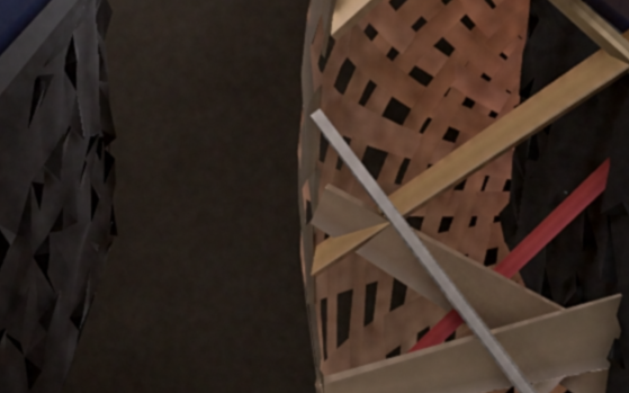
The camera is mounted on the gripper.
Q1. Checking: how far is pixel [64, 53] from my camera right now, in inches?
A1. 2.7 inches

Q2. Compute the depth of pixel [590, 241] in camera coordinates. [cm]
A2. 6.8 centimeters

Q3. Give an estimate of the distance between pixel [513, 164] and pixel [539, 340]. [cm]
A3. 2.9 centimeters

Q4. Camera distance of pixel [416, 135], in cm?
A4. 15.0 centimeters

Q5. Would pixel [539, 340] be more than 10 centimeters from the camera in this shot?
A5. No

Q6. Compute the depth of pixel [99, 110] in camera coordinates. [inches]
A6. 3.3 inches

